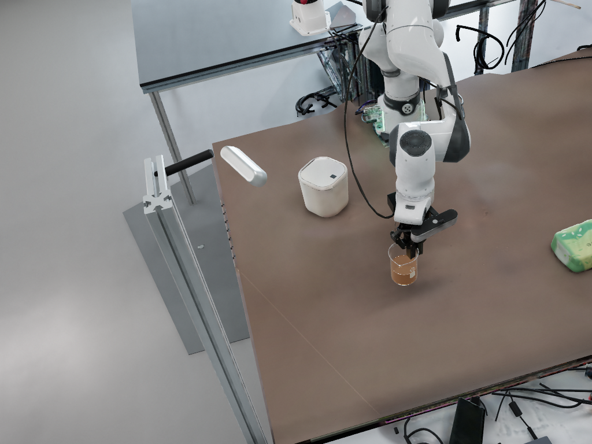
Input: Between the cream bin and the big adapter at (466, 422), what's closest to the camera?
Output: Looks like the big adapter.
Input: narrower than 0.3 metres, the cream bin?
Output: Yes.
